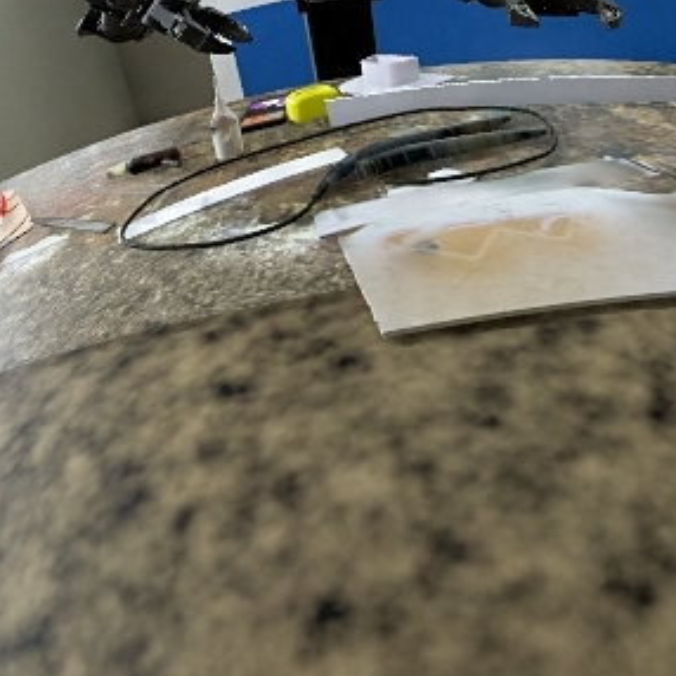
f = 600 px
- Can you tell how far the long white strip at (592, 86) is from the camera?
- 80.3 centimetres.
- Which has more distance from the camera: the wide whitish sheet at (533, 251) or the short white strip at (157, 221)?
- The short white strip.
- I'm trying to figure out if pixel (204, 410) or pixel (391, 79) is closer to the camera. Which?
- Pixel (204, 410).
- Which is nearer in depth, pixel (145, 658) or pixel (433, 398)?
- Pixel (145, 658).
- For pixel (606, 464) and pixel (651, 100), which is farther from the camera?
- Pixel (651, 100).
